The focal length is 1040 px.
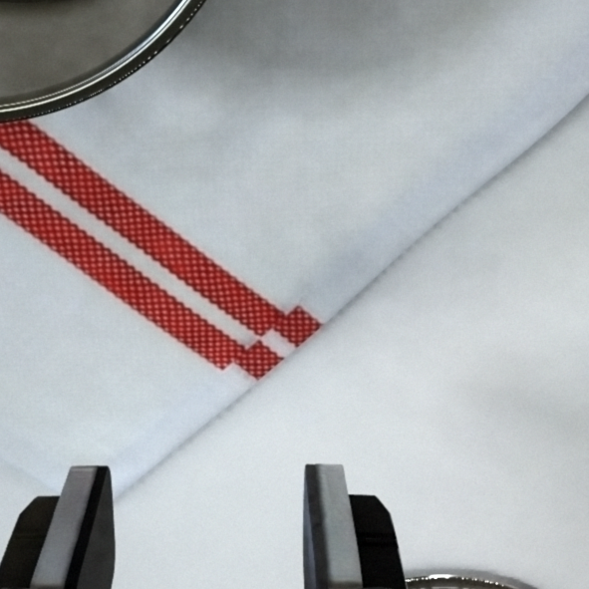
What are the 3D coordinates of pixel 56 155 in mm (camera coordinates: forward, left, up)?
(242, 55, 32)

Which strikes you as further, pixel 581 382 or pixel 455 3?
pixel 581 382

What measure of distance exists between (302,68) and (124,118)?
0.042 m

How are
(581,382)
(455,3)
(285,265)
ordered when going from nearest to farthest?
(455,3), (285,265), (581,382)

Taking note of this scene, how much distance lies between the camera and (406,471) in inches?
11.67

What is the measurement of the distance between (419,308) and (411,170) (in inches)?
1.55

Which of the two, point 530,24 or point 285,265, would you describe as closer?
point 530,24

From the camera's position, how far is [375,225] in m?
0.255

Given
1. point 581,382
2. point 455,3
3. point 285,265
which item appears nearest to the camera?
point 455,3

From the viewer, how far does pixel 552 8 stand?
23.1 cm

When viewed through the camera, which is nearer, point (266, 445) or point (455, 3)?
point (455, 3)

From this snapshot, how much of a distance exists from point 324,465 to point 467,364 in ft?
0.374

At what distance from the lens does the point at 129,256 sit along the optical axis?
25.7cm

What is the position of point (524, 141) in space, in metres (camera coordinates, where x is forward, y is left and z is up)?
(0.243, -0.053, 0.035)

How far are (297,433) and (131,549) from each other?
6.6cm

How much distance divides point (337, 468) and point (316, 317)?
0.316 feet

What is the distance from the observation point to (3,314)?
10.38 inches

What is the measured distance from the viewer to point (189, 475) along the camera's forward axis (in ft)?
0.966

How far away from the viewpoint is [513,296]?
269mm

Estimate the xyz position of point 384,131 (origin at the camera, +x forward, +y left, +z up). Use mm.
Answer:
(242, -21, 37)

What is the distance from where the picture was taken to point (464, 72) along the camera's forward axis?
0.773ft

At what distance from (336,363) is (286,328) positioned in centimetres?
1.9

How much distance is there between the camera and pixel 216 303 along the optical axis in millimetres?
263
